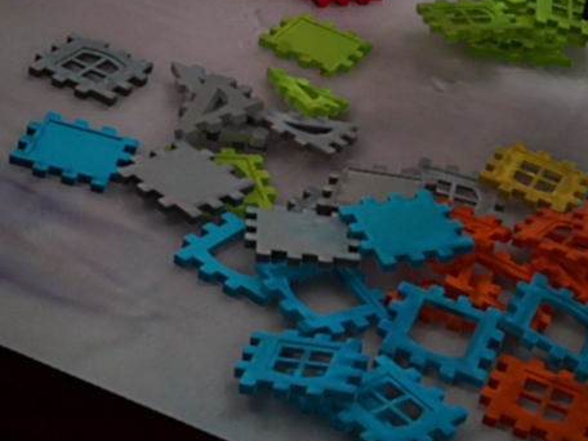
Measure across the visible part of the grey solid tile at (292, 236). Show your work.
Real size ≈ 5.4 cm
Edge pixels: (244, 231), (358, 245)
Size in pixels = √((358 - 244)² + (245 - 231)²) = 115 px
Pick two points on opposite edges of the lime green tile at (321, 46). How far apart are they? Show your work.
Real size ≈ 5.5 cm
Edge pixels: (272, 26), (359, 62)
Size in pixels = √((359 - 272)² + (62 - 26)²) = 94 px
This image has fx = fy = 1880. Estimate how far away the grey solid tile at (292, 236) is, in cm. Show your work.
Distance = focal length × real size / size in pixels = 1880 × 5.4 / 115 = 88.3 cm
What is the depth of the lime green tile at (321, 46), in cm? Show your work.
Distance = focal length × real size / size in pixels = 1880 × 5.5 / 94 = 110.0 cm
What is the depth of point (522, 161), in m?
1.01
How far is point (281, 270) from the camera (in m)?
0.87
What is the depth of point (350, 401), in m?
0.79
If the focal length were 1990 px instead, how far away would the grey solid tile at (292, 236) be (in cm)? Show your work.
Distance = focal length × real size / size in pixels = 1990 × 5.4 / 115 = 93.4 cm
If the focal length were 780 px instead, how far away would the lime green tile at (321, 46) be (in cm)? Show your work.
Distance = focal length × real size / size in pixels = 780 × 5.5 / 94 = 45.6 cm
